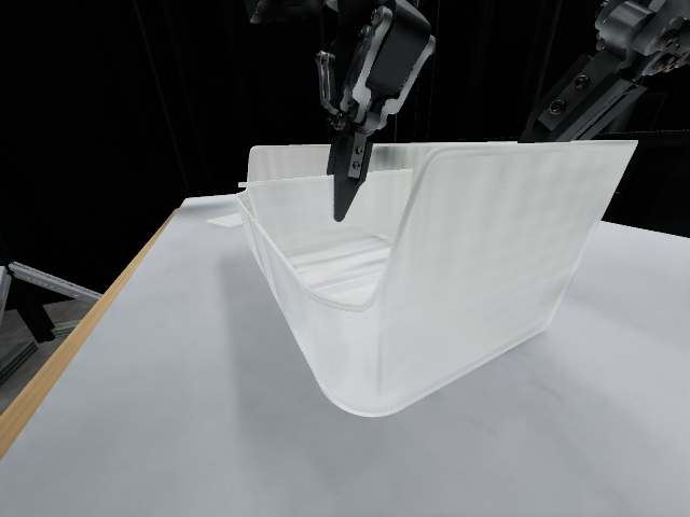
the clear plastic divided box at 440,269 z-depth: 7.1 centimeters.
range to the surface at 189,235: 30.1 centimeters.
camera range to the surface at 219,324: 15.0 centimeters.
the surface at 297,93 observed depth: 136.6 centimeters.
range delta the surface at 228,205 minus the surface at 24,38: -58.2 centimeters.
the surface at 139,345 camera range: 13.6 centimeters.
